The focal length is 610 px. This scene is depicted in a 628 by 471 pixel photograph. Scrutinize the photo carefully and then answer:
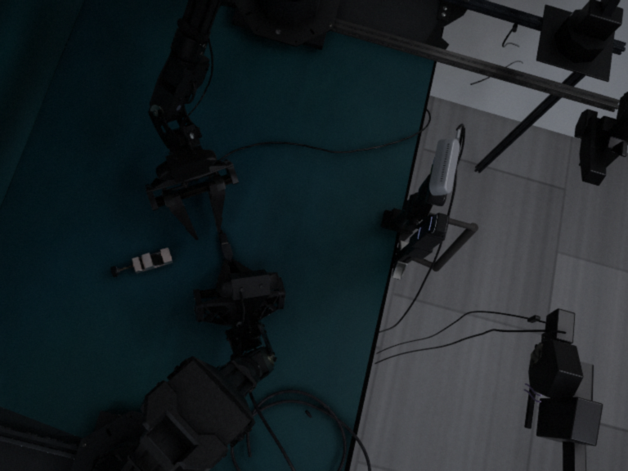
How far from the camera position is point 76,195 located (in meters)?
1.095

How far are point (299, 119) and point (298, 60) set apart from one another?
5.11 inches

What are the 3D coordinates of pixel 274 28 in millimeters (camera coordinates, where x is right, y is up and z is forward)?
(-78, 406, 1201)

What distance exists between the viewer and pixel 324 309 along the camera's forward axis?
1098 millimetres

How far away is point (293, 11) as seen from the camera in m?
1.163

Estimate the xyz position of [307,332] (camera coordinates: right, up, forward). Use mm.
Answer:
(-12, -171, 1084)

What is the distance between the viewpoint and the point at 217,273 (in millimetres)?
1091

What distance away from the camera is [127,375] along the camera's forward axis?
3.369 feet

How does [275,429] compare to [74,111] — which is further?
[74,111]

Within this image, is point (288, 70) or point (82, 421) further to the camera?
point (288, 70)

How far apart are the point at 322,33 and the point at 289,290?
0.514m

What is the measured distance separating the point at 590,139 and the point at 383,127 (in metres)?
0.380

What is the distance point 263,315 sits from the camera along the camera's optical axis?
104.3 cm

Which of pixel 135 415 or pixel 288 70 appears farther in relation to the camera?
pixel 288 70

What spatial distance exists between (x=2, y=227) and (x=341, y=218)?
1.965 ft

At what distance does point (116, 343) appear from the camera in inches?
40.86

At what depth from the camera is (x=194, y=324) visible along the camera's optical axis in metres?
1.063

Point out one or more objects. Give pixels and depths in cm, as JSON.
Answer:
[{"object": "white block clamp", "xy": [163, 256], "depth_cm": 106.3}, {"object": "coiled dark grey cable", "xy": [265, 407], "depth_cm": 103.3}]
